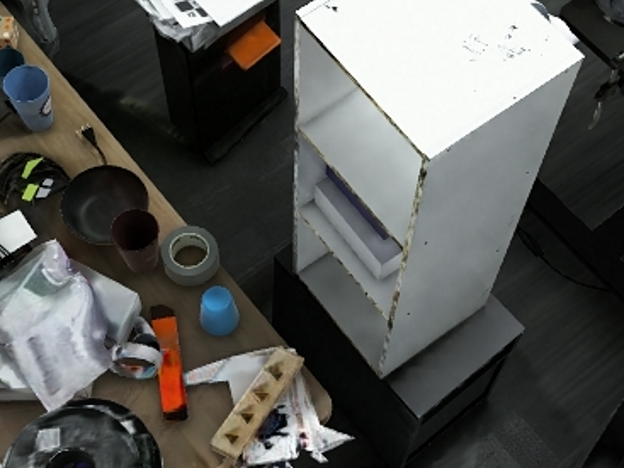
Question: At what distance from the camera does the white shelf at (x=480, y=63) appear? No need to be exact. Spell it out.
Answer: one hundred sixty-five centimetres

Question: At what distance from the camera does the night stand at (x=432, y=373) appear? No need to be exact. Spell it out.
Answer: two hundred thirty-nine centimetres

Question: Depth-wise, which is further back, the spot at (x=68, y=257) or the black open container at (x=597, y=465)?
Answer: the black open container at (x=597, y=465)

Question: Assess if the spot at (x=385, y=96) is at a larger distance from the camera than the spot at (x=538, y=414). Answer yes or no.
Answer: no

